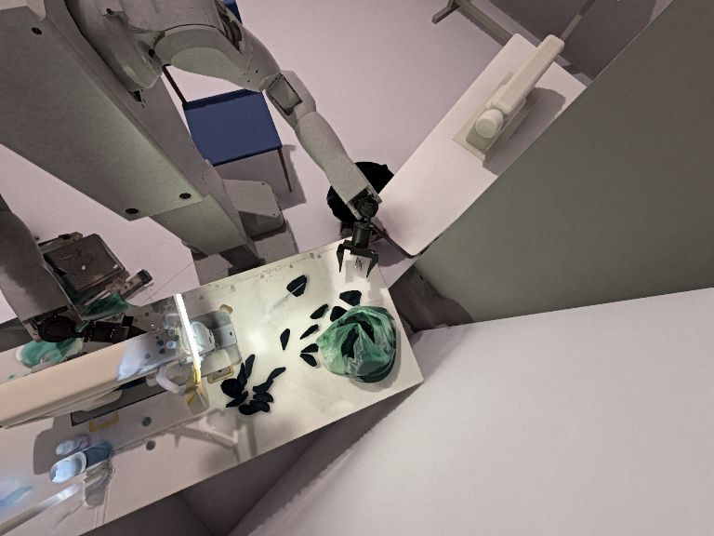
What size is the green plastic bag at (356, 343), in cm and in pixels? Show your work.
Actual size ≈ 23.9 cm
Opposite edges: (316, 343), (395, 343)
Size in pixels = 395 - 316 = 79 px
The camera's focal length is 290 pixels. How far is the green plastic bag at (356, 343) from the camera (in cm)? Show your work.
Distance = focal length · actual size / size in pixels = 290 · 23.9 / 79 = 87.7 cm
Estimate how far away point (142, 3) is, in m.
0.420
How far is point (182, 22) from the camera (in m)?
0.435
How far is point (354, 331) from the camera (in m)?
0.880
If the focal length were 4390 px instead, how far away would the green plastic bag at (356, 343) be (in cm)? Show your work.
Distance = focal length · actual size / size in pixels = 4390 · 23.9 / 79 = 1328.1 cm
